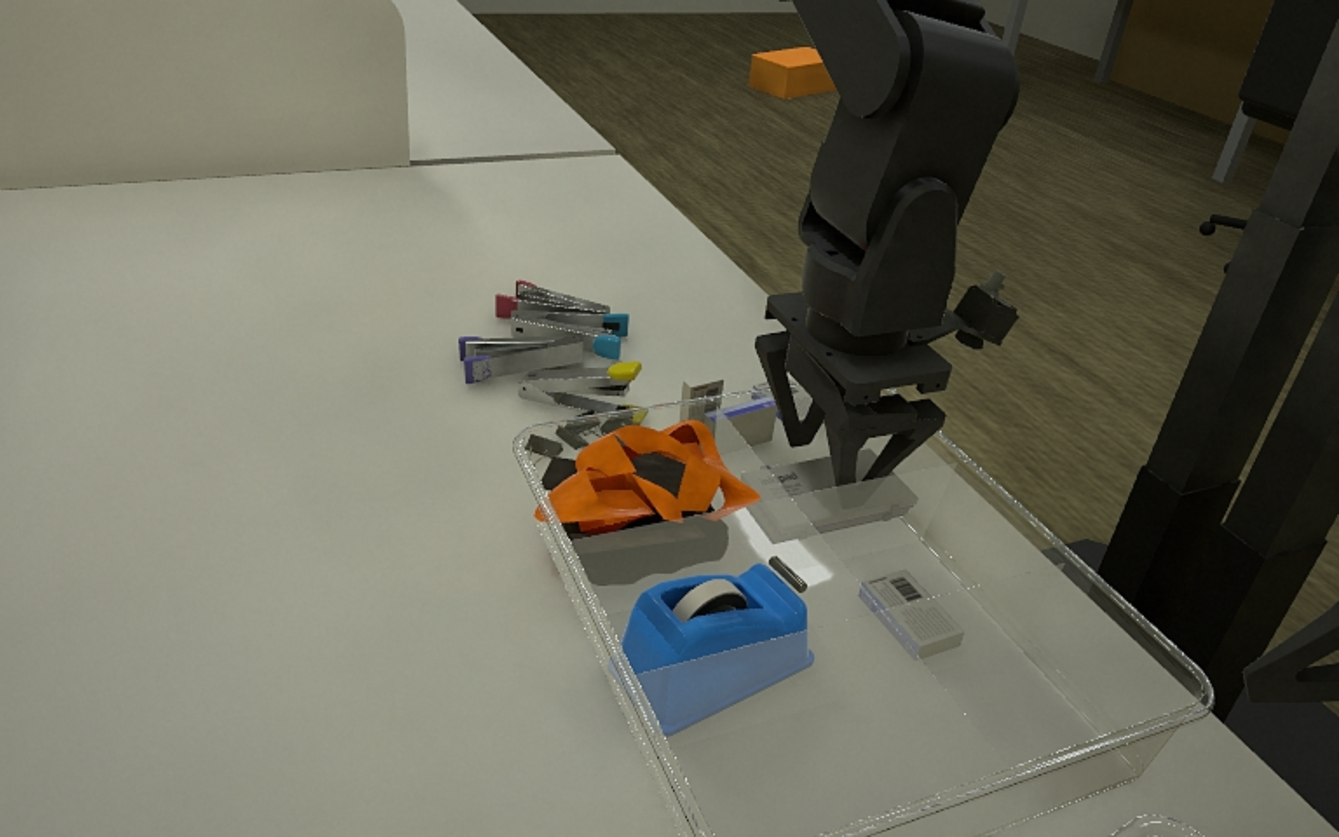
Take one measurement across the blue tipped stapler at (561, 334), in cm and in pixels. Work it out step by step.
Real size ≈ 8.8 cm
Edge pixels: (510, 332), (618, 337)
Size in pixels = √((618 − 510)² + (337 − 332)²) = 108 px
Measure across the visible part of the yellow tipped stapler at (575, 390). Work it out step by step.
Real size ≈ 8.2 cm
Edge pixels: (519, 396), (629, 386)
Size in pixels = √((629 − 519)² + (396 − 386)²) = 110 px
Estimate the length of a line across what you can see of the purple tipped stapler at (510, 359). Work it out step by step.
Real size ≈ 9.5 cm
Edge pixels: (460, 360), (583, 358)
Size in pixels = √((583 − 460)² + (360 − 358)²) = 123 px
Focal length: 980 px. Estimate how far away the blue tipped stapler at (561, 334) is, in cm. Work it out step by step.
Depth = focal length × real size ÷ size in pixels = 980 × 8.8 ÷ 108 = 79.9 cm
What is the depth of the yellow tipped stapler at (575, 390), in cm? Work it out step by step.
Depth = focal length × real size ÷ size in pixels = 980 × 8.2 ÷ 110 = 73.1 cm
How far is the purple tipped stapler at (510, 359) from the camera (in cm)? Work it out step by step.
Depth = focal length × real size ÷ size in pixels = 980 × 9.5 ÷ 123 = 75.7 cm
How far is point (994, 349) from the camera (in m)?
2.457
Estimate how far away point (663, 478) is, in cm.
55.6
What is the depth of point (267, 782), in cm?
43.0
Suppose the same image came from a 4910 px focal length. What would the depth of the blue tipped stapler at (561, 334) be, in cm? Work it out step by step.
Depth = focal length × real size ÷ size in pixels = 4910 × 8.8 ÷ 108 = 400.1 cm
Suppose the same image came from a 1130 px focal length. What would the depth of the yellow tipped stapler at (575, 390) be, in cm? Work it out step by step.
Depth = focal length × real size ÷ size in pixels = 1130 × 8.2 ÷ 110 = 84.2 cm
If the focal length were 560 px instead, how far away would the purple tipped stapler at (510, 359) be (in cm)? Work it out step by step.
Depth = focal length × real size ÷ size in pixels = 560 × 9.5 ÷ 123 = 43.3 cm
